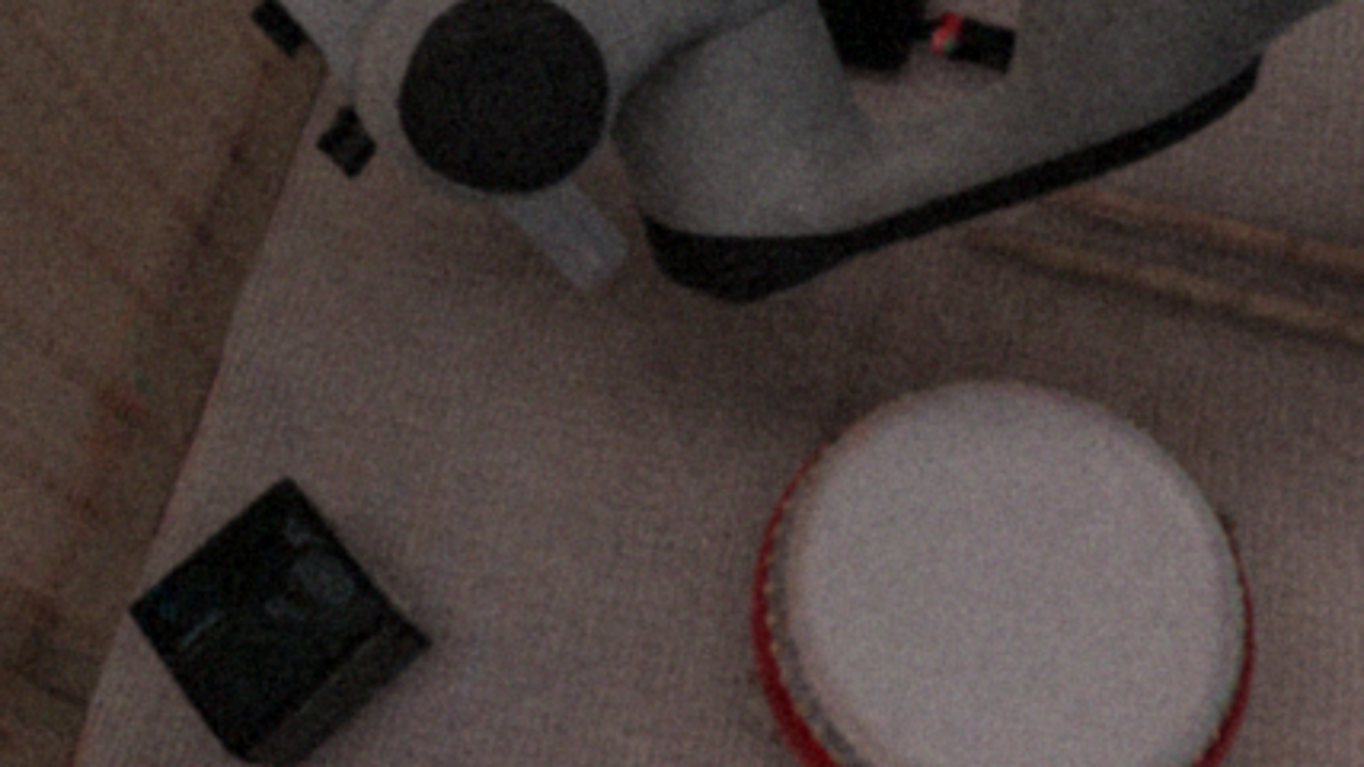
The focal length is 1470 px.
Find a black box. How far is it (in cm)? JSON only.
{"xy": [289, 643], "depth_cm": 76.9}
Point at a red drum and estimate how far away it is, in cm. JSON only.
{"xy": [1020, 672], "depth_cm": 65.9}
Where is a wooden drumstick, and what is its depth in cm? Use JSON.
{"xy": [1074, 263], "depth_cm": 86.7}
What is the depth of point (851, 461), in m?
0.712
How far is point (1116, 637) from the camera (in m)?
0.660
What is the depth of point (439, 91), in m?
0.491
